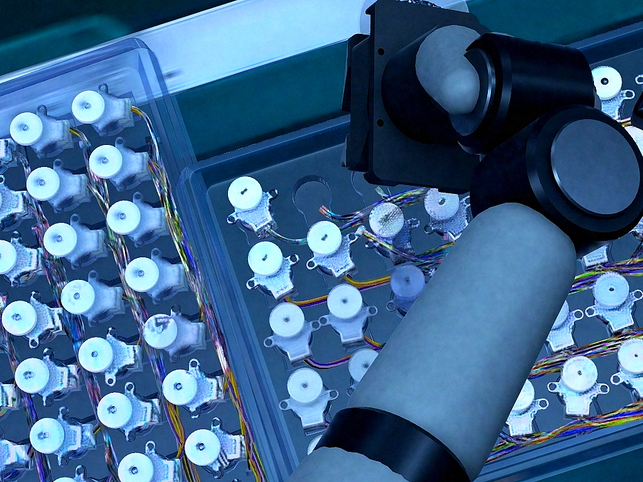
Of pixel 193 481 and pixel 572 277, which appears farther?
pixel 193 481

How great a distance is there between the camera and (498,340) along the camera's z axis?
1.901 feet

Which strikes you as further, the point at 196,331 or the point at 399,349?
the point at 196,331

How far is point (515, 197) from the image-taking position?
0.63m

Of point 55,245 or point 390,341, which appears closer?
point 390,341

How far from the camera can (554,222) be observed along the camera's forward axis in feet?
2.02

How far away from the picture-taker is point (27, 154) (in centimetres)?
94.8

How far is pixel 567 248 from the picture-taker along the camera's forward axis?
2.011 ft

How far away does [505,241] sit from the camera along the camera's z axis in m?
0.60

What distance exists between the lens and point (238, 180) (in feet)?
3.00

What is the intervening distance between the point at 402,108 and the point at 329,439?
247 millimetres

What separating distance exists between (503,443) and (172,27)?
360mm

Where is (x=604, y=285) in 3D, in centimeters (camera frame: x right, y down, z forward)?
(17.4, 2.8, 87.9)

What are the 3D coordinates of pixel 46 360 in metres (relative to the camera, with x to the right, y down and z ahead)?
(-0.174, 0.076, 0.905)

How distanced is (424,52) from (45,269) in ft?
1.08

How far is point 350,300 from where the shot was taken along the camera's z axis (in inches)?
35.02

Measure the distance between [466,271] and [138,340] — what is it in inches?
14.26
